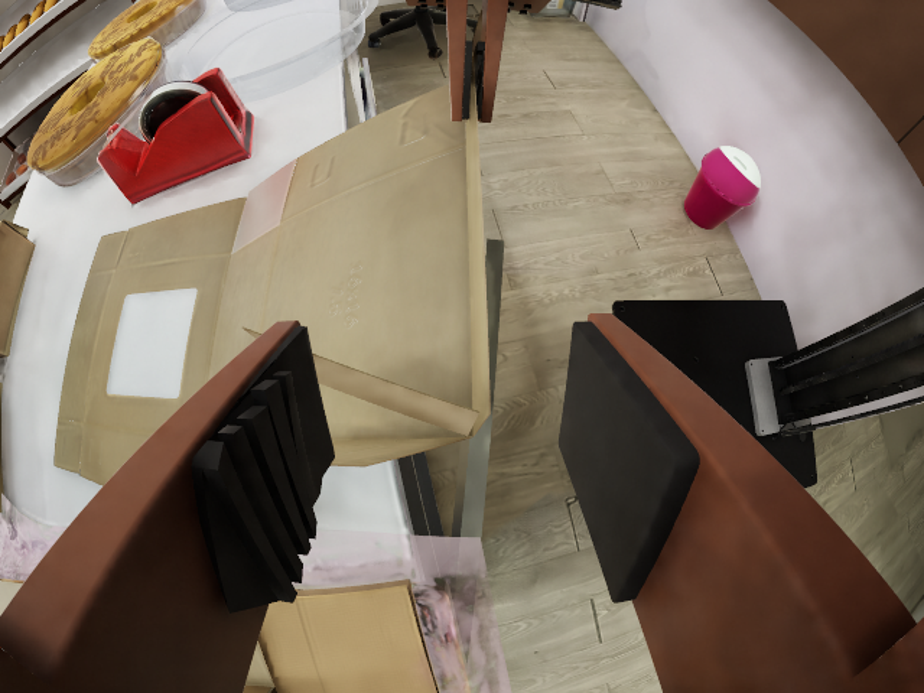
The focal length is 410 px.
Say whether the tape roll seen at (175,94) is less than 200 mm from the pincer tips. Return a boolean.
False

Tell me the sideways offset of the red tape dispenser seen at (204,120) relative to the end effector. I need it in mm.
left by 232

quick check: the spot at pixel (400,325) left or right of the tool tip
left

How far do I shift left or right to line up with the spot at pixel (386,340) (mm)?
left by 31

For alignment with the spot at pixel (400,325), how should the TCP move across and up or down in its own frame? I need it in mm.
left by 24, down by 38

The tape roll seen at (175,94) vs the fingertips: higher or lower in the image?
Higher

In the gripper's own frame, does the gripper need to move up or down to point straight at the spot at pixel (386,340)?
down

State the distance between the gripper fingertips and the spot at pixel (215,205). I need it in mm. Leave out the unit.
385

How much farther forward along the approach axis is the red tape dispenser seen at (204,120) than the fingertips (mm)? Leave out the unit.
297

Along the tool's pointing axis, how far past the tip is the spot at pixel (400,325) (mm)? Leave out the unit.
128

